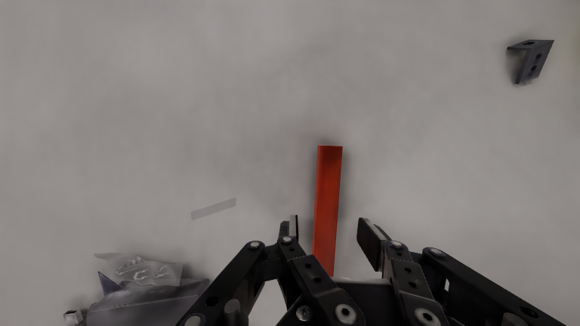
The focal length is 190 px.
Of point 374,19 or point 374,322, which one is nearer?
point 374,322

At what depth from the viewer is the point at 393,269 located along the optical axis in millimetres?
83

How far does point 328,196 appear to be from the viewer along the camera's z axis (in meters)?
0.151

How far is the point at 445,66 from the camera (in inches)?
6.07

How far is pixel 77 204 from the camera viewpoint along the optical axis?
175mm

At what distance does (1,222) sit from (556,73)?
20.04 inches

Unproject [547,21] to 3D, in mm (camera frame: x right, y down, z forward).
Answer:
(204, -112, 149)

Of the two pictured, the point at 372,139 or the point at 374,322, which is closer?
the point at 374,322

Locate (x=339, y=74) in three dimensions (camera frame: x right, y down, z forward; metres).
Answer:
(0.041, -0.074, 0.157)

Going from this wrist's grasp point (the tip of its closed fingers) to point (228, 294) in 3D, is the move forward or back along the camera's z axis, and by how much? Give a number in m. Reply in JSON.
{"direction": "back", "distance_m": 0.087}

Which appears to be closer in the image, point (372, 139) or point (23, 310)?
point (372, 139)

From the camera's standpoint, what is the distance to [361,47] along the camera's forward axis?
0.504 ft

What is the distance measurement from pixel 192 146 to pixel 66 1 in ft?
0.502

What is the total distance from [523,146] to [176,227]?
0.315 meters

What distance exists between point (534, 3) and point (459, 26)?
58 mm

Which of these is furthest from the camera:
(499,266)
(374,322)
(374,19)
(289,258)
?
(499,266)

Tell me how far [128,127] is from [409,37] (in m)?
0.249

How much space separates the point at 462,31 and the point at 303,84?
0.134 m

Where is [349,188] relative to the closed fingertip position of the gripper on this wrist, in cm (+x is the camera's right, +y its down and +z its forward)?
(2.2, -3.0, 0.7)

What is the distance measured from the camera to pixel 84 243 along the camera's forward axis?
17.9cm

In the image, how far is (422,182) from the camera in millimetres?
166

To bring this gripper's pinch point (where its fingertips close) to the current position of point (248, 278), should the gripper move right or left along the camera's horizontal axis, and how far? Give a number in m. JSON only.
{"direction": "left", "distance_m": 0.050}

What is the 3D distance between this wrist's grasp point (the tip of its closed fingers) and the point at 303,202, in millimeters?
27

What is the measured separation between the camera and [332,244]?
0.156m

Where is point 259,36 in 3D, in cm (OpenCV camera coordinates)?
(-2.5, -10.4, 15.4)

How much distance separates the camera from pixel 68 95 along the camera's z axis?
0.163 m

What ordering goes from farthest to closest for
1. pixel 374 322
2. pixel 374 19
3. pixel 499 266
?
pixel 499 266 > pixel 374 19 > pixel 374 322
